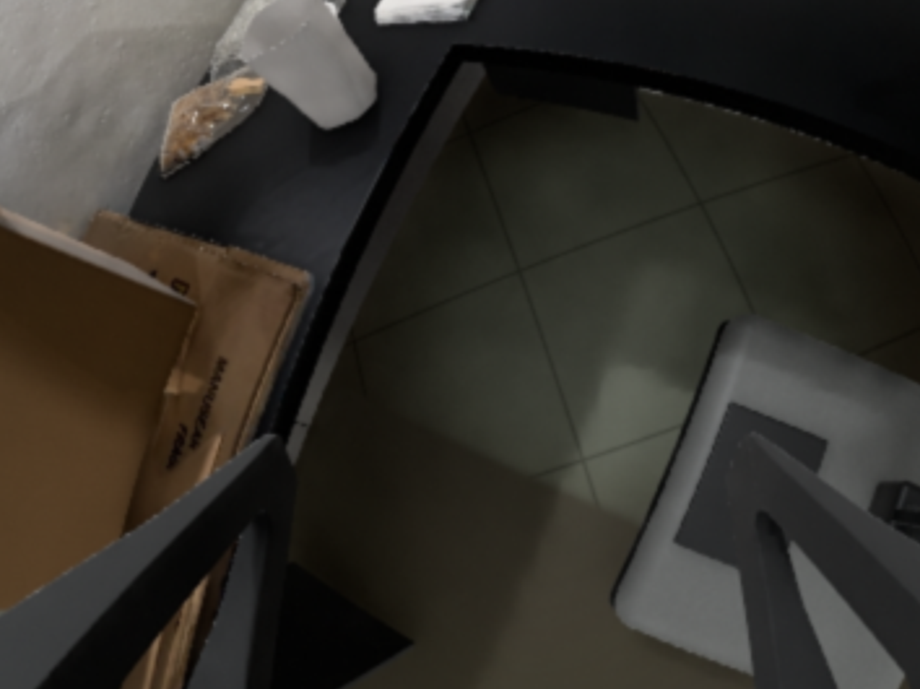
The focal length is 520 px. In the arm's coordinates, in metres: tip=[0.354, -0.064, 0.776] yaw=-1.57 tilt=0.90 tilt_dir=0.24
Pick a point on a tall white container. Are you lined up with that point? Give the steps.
Tall white container: pixel (305, 63)
Where the gripper would land if lowered vertically: (636, 471)
Offset right in the image ≈ -0.185 m
Offset up in the image ≈ 0.277 m
Image right, in the arm's axes = (cos(yaw), sin(yaw)) = (cos(-1.57), sin(-1.57)) = (0.001, -1.000)
Image up, in the arm's axes = (-sin(yaw), cos(yaw)) = (1.000, 0.001)
Move = offset right × image right + offset up × image up = -0.185 × (0.001, -1.000) + 0.277 × (1.000, 0.001) = (0.277, 0.185) m
Goal = tip + move = (0.354, -0.064) + (0.277, 0.185) = (0.631, 0.121) m
Length of the move = √(0.277² + 0.185²) = 0.333 m
Lined up (within 0.02 m)? 0.333 ≥ 0.02, so no
